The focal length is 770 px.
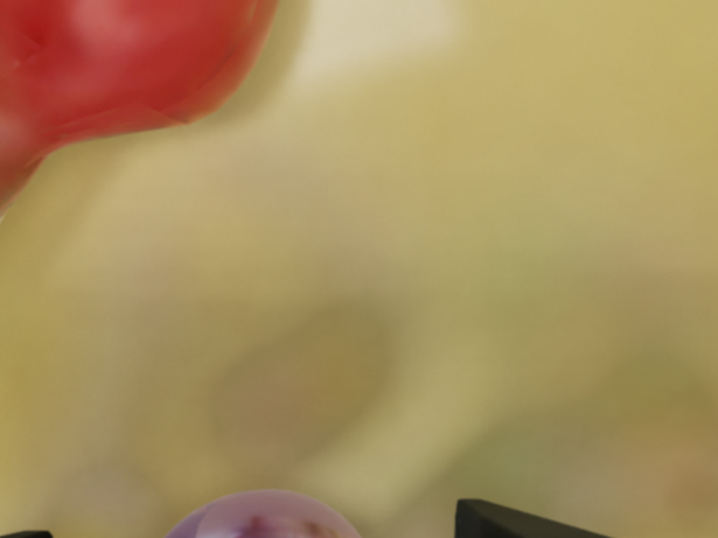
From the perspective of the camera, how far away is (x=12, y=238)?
0.082 metres

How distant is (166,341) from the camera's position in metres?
0.085

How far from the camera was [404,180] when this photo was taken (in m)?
0.078

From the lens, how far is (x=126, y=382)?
0.087 metres

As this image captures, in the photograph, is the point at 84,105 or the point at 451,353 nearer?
the point at 84,105

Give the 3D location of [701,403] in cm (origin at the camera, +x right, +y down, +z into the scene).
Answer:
(3.8, 1.5, 8.4)

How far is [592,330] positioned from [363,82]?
3.5 cm

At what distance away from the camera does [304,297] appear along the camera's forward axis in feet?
0.270

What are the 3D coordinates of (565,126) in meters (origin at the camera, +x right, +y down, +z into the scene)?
(0.020, -0.014, 0.075)

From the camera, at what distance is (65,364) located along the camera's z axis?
0.284ft

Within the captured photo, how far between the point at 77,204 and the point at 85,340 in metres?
0.016

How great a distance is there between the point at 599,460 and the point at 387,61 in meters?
0.050

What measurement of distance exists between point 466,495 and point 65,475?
4.8 centimetres

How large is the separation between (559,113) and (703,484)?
0.046 meters

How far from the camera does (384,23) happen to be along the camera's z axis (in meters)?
0.073

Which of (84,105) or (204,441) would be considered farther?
(204,441)

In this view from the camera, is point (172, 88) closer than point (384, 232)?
Yes

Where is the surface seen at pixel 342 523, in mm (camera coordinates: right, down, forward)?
(-2, 27, 82)

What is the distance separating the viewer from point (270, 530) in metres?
0.076

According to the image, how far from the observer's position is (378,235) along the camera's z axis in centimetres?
8.0
